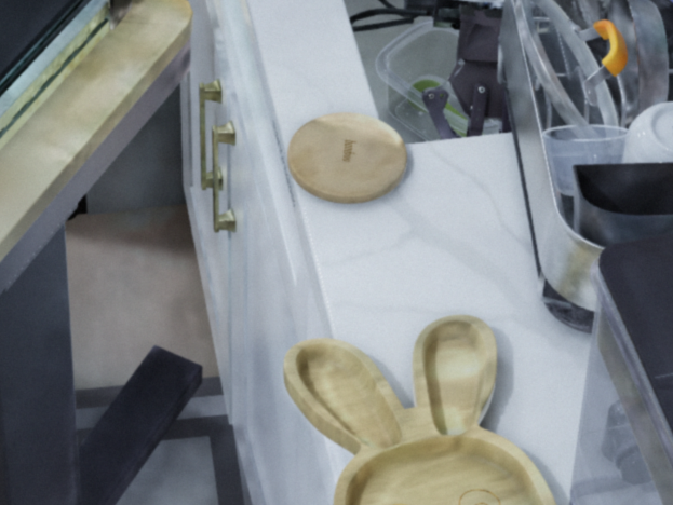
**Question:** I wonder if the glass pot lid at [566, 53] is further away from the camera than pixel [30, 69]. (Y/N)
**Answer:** N

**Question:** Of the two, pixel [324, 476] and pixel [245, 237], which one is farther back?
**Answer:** pixel [245, 237]

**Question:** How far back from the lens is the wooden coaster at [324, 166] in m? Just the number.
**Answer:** 1.7

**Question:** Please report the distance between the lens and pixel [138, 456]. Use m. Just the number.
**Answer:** 2.5

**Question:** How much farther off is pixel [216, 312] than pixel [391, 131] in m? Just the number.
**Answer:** 0.8

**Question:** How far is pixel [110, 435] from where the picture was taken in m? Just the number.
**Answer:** 2.5

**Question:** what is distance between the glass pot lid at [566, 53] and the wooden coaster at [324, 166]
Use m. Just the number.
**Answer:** 0.2

